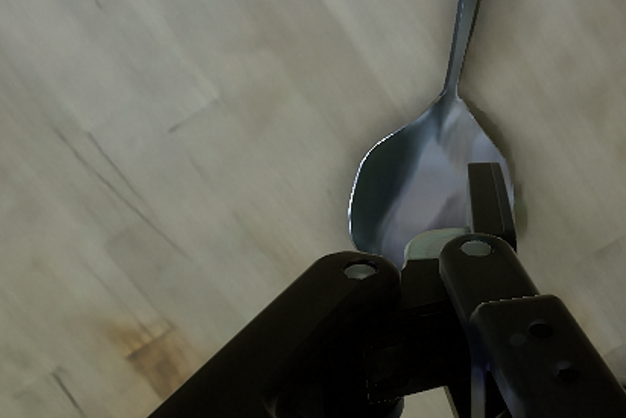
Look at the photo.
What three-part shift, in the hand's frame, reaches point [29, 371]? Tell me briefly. I'd say 19 cm left, 12 cm down and 9 cm forward.
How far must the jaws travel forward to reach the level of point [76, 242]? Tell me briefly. 10 cm forward.
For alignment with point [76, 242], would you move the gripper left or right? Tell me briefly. I'm going with left.
